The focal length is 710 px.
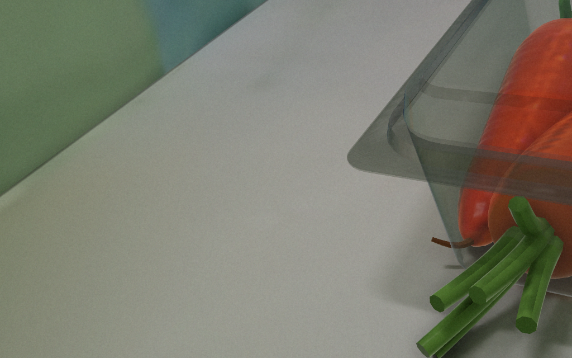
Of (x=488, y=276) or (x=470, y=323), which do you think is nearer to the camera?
(x=488, y=276)

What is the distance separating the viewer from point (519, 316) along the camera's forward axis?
19.7cm

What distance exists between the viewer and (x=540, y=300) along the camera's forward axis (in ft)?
0.664

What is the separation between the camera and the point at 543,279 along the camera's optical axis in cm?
21.0

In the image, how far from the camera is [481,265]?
8.63 inches

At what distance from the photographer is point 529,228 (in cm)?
21.8

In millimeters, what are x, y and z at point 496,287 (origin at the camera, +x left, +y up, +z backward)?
(-60, -31, -202)

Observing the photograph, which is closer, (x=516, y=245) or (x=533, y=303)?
(x=533, y=303)

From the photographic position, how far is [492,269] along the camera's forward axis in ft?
0.684

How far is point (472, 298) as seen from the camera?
203 millimetres

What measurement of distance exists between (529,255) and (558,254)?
14 millimetres

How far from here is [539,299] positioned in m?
0.203

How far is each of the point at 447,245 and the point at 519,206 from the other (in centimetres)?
4.8

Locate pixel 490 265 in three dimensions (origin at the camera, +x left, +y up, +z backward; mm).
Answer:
(-64, -27, -220)

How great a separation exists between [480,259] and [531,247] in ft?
0.051

